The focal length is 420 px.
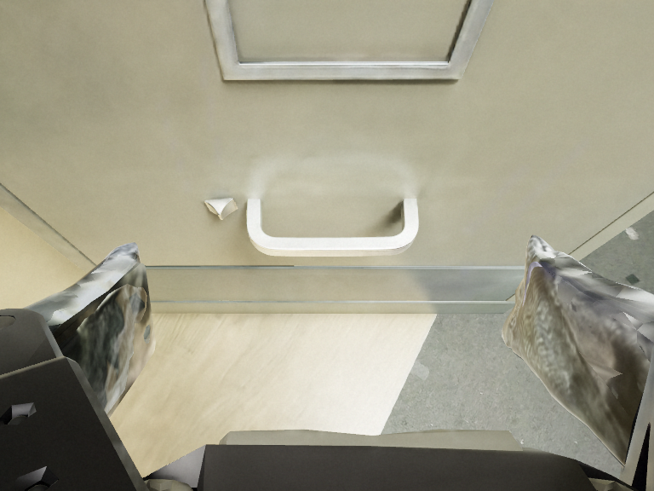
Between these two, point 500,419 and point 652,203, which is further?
point 500,419

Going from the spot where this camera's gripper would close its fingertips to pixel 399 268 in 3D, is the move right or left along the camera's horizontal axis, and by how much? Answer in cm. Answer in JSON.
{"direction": "right", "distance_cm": 5.5}

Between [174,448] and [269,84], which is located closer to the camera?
[269,84]

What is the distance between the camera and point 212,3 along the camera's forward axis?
0.415ft

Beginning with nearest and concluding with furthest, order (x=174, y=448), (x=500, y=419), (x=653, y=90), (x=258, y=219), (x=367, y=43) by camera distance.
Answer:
(x=367, y=43) < (x=653, y=90) < (x=258, y=219) < (x=174, y=448) < (x=500, y=419)

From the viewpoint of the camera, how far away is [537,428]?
1.236 meters

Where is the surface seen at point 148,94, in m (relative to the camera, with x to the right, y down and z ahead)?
(-0.070, -0.059, 0.160)

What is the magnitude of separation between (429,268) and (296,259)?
103mm

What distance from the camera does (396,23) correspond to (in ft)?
0.450

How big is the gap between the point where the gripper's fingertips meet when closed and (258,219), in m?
0.118

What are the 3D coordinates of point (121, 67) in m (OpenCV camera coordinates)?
(-0.075, -0.065, 0.149)

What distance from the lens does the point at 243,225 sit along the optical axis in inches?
10.19

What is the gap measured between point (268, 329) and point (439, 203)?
248mm

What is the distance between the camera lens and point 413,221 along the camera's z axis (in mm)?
229

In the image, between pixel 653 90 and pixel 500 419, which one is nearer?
pixel 653 90

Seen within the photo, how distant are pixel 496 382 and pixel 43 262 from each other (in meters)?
1.238

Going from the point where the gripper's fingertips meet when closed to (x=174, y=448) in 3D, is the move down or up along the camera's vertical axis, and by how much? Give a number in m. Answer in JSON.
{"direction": "down", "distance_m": 0.177}

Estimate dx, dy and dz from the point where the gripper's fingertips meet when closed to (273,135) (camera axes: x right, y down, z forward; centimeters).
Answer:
(-2.5, -5.6, 6.9)

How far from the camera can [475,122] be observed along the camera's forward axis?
0.181 metres

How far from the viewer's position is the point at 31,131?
177mm

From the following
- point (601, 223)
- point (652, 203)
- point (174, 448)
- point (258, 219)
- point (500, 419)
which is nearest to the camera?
point (258, 219)

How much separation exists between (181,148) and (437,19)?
119 millimetres

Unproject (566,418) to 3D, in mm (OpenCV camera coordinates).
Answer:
(694, 503, 1252)

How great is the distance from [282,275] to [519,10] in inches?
9.62

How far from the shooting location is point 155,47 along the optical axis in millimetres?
142

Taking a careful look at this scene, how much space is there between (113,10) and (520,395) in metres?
1.410

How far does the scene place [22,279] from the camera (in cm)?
43.6
